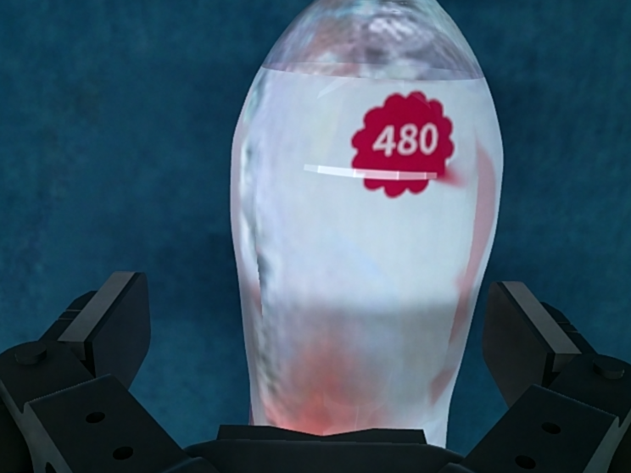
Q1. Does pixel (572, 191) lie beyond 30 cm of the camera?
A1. no

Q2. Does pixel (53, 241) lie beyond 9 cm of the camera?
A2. yes

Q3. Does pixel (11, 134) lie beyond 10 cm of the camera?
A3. yes

